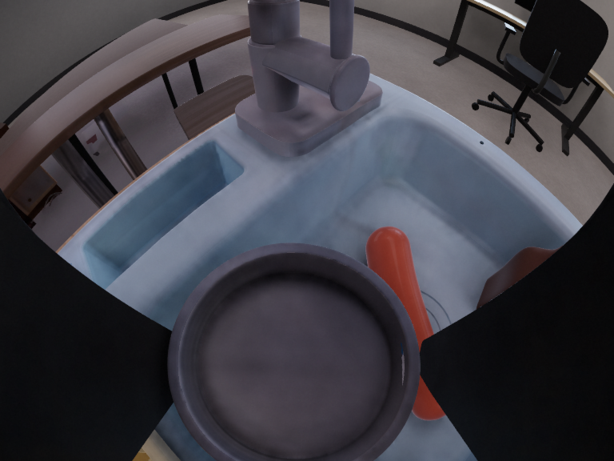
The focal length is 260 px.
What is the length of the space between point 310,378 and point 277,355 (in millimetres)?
11

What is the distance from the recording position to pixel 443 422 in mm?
110

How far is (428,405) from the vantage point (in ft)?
0.317

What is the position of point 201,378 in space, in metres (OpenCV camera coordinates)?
(-0.030, 0.042, 0.063)

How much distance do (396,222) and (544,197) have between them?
0.110 m

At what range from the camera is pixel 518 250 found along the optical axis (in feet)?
0.472

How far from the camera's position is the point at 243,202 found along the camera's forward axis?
11.5 centimetres

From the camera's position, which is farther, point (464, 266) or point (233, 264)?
point (464, 266)

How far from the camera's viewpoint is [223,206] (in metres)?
0.114

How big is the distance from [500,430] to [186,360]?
0.249ft

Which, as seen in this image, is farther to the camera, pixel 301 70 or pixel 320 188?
pixel 320 188

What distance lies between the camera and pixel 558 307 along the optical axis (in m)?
0.026

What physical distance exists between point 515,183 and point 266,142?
15.2 cm

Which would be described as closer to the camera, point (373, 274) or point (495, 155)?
point (373, 274)

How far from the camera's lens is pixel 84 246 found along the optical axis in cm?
10.3

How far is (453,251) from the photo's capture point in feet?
0.547

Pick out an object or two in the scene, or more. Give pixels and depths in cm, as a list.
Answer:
- grey faucet handle [344, 86]: 9.2 cm

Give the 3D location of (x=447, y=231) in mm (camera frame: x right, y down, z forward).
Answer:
(102, 1, 174)
